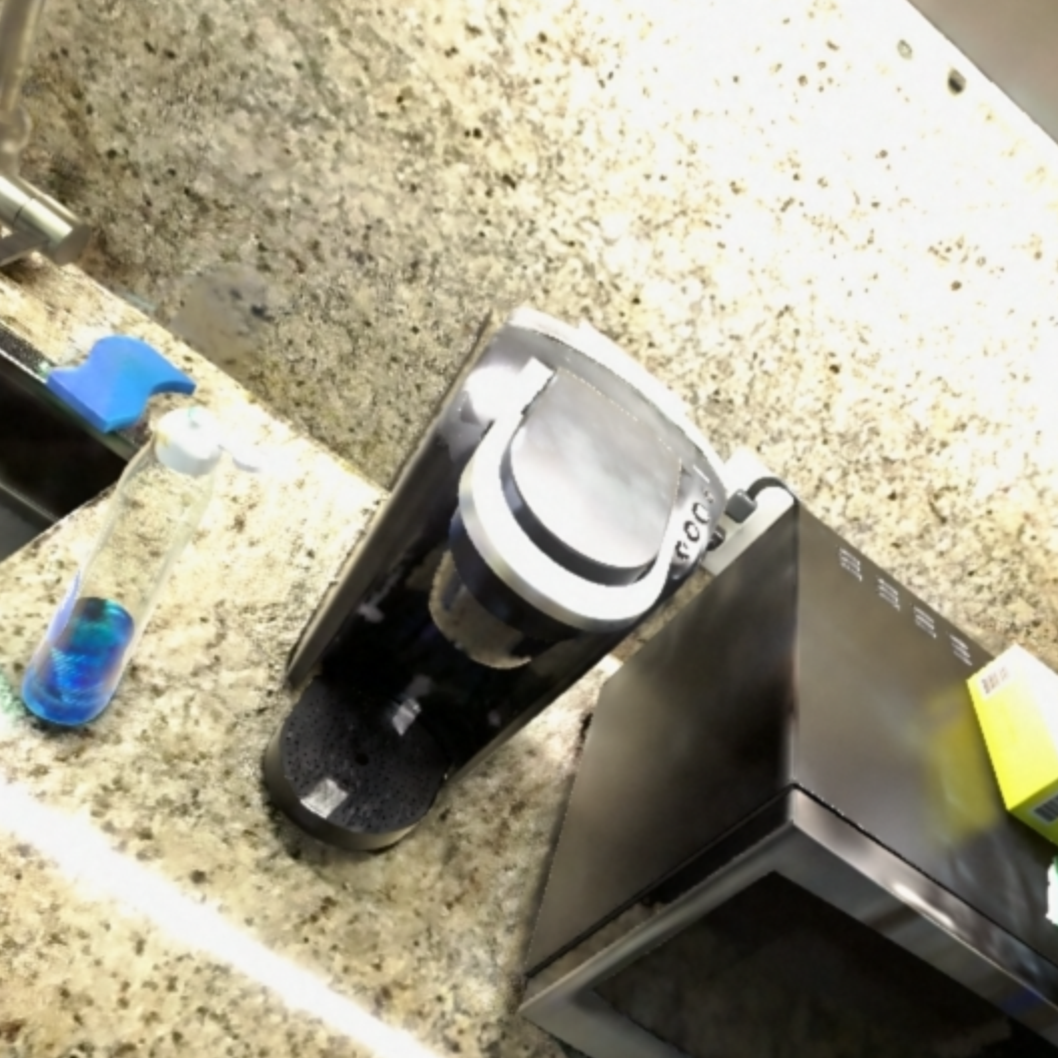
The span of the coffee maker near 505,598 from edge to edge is 0.174 m.
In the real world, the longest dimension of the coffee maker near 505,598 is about 0.300 m.
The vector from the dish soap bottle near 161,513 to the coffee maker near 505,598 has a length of 0.185 m.
